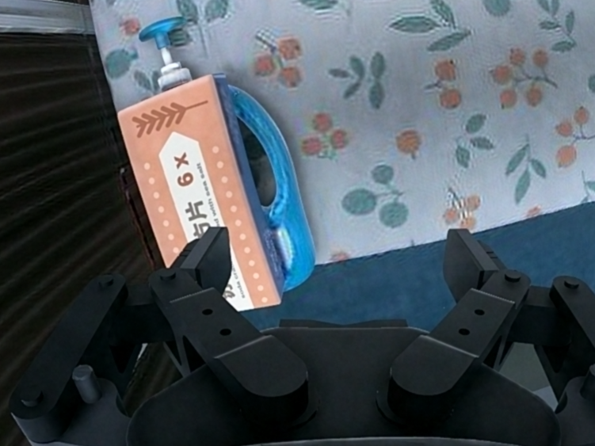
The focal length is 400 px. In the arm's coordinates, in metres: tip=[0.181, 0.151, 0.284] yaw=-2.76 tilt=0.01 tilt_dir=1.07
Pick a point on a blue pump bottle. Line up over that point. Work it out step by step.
Blue pump bottle: pixel (294, 232)
Where the gripper would land: (335, 135)
Error right in the image ≈ -0.038 m
Error up in the image ≈ -0.083 m
Image right, in the arm's axes = (cos(yaw), sin(yaw)) = (cos(-2.76), sin(-2.76)) = (-0.928, -0.372)
Image up, in the arm's axes = (-sin(yaw), cos(yaw)) = (0.372, -0.928)
Move = error right × image right + error up × image up = -0.038 × (-0.928, -0.372) + (-0.083) × (0.372, -0.928) = (0.004, 0.091) m
New position = tip + move = (0.181, 0.151) + (0.004, 0.091) = (0.185, 0.242) m
Length of the move = √(0.004² + 0.091²) = 0.091 m
Lined up already (within 0.02 m)? 0.091 ≥ 0.02, so no
